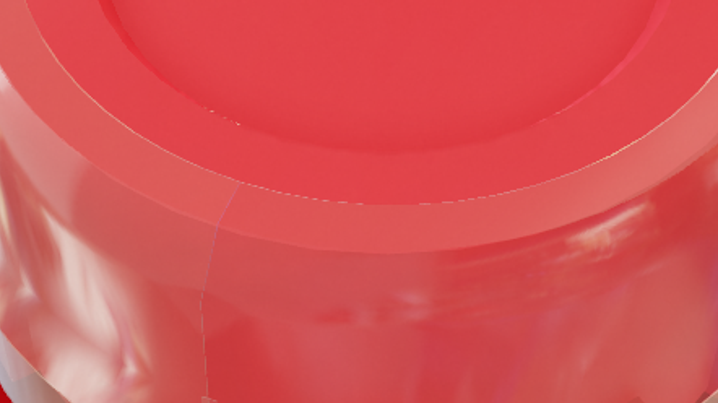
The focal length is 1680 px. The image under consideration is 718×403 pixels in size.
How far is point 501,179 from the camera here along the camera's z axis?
0.074 metres

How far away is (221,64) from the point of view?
8.0cm

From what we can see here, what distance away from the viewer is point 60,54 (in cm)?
7.9

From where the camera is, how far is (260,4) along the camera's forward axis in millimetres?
82

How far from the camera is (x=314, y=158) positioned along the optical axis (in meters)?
0.075

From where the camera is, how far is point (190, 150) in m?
0.075

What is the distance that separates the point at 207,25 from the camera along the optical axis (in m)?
0.081

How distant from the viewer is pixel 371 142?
0.077 meters
